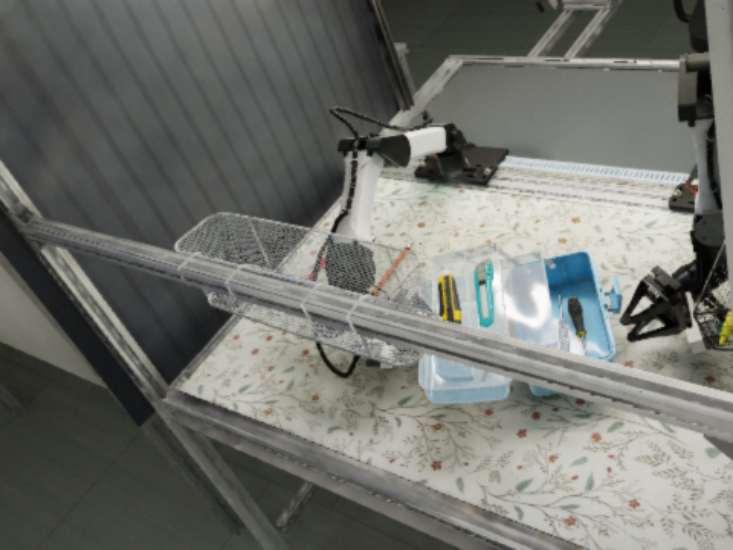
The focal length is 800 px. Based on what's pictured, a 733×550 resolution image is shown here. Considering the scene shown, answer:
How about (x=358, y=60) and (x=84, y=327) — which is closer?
(x=84, y=327)

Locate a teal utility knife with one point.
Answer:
(486, 317)

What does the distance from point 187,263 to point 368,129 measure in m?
1.067

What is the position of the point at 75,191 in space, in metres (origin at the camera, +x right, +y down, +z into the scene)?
(-0.526, -0.151, 1.464)

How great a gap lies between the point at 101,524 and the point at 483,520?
166.5cm

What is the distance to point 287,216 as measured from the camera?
1.904m

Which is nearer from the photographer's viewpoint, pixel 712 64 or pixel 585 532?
pixel 712 64

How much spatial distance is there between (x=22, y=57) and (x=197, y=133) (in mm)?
387

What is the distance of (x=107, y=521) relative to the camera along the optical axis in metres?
2.481

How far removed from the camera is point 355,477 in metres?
1.343

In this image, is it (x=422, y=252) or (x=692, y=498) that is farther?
(x=422, y=252)

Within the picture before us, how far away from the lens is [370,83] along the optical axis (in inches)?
80.69

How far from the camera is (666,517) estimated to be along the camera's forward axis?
1.096 meters

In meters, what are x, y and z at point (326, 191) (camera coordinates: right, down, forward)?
(-0.101, -0.209, 2.001)

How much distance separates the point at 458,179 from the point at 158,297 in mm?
714

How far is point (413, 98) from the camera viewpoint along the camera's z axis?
2203mm

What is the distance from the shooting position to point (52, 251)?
4.719 ft

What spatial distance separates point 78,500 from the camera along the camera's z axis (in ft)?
8.497
